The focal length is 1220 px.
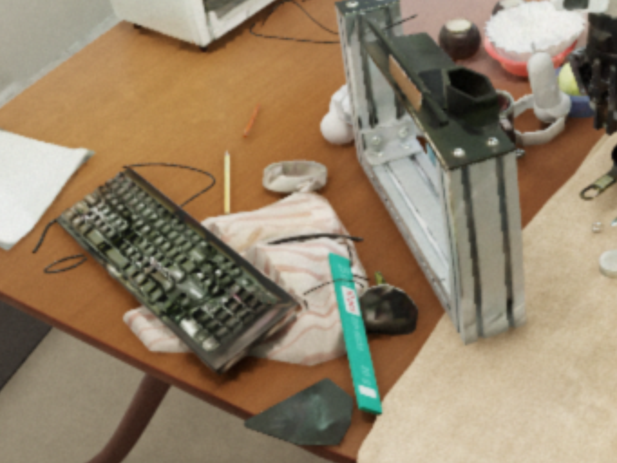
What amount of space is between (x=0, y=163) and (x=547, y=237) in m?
0.863

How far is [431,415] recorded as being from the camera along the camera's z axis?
4.574 feet

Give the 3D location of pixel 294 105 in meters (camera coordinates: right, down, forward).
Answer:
(-0.023, -0.199, 1.937)

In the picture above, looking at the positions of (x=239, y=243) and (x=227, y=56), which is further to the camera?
(x=227, y=56)

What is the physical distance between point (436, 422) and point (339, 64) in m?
0.804

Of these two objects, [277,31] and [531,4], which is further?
[277,31]

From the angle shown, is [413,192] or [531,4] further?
[531,4]

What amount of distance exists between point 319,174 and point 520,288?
409mm

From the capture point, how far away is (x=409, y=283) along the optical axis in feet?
5.166

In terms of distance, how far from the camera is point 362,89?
167.9 cm

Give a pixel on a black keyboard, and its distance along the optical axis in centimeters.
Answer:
(163, 279), 160.4 centimeters

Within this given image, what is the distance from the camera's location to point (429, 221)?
63.02 inches

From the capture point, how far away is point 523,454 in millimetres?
1328

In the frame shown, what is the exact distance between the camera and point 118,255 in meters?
1.668

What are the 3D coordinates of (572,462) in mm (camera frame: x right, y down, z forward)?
(283, 247, 1309)

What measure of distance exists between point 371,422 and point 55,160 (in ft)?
2.483

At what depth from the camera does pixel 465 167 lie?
4.304 feet

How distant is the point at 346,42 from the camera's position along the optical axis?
163.5 cm
